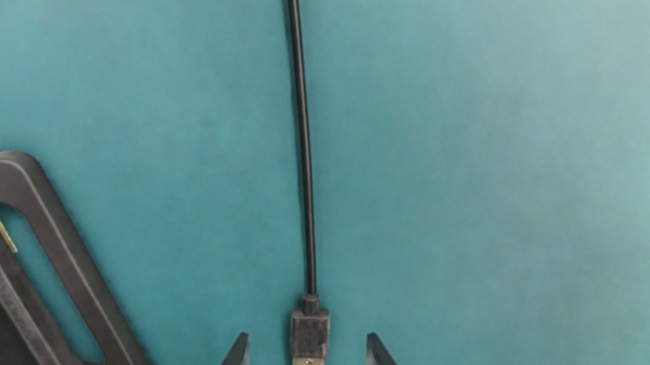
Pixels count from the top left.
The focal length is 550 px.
Input: How far to the left or right of where the gripper is pointing is the usb plug, in centimeters?
Output: 0.1 cm left
Input: Compute the displacement from the fingertips to the spot at pixel (417,168) in the end-effector frame.
(A) 3.6 cm left, 5.5 cm up and 2.0 cm forward
(B) 3.6 cm right, 5.5 cm up and 2.0 cm forward
(C) 3.6 cm left, 5.5 cm down and 2.0 cm forward
(D) 3.6 cm right, 5.5 cm down and 2.0 cm forward
Output: (B)
Input: In the wrist camera image, what side-to-side and up-down translation aligns the tool tip with the spot at pixel (344,27)?
(A) 1.1 cm right and 9.8 cm down
(B) 1.1 cm right and 9.8 cm up
Output: (B)
Input: As viewed from the wrist camera, by how much is the usb plug above or below the gripper's line, in centimeters?
Output: 1.9 cm down
